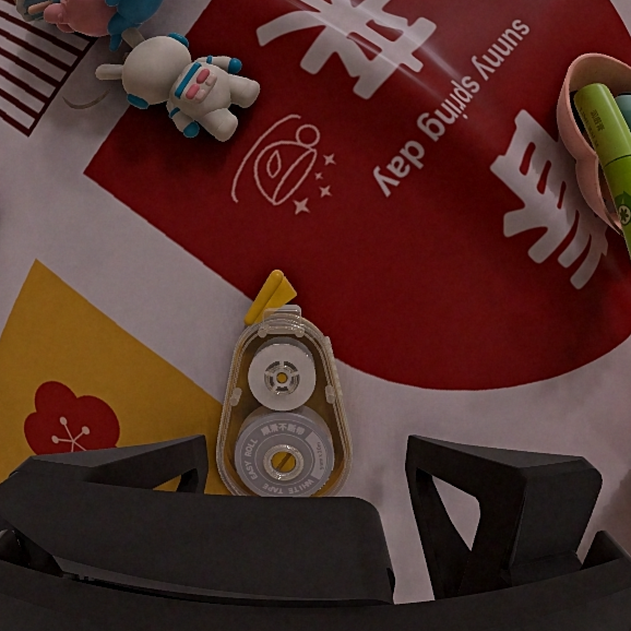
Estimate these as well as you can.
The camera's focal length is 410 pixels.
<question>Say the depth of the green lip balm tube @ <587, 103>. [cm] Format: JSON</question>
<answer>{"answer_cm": 11.3}</answer>
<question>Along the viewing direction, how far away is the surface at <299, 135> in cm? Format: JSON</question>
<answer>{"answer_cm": 13.1}</answer>
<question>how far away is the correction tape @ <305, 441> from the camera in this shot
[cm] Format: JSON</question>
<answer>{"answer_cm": 13.5}</answer>
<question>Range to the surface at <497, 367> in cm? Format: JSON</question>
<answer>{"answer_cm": 14.8}</answer>
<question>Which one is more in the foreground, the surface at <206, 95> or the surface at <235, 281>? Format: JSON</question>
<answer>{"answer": "surface at <206, 95>"}</answer>
